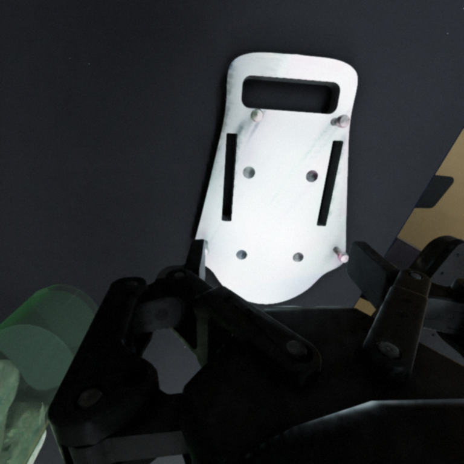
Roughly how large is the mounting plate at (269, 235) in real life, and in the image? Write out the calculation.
Actual size ≈ 27.9 cm
Opposite edges: (268, 303), (282, 53)
Size in the image = sqrt((282 - 268)^2 + (303 - 53)^2) = 250 px
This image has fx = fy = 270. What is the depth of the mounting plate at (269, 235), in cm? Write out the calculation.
Depth = focal length * actual size / size in the image = 270 * 27.9 / 250 = 30.1 cm
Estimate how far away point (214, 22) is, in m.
0.26
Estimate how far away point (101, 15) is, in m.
0.25
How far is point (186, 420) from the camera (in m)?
0.06
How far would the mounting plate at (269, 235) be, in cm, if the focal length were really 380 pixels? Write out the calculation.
Depth = focal length * actual size / size in the image = 380 * 27.9 / 250 = 42.4 cm
